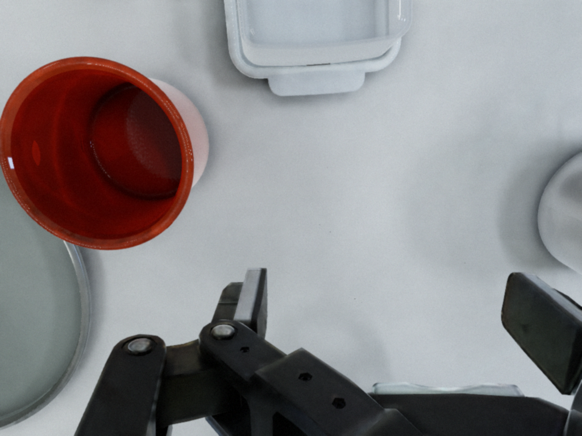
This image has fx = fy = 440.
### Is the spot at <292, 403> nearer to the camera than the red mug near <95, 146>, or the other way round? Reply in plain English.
The spot at <292, 403> is closest.

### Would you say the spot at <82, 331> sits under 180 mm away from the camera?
No.

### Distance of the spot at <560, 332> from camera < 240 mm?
Yes.

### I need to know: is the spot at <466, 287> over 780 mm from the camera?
No.

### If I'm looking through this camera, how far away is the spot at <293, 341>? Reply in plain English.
About 327 mm.

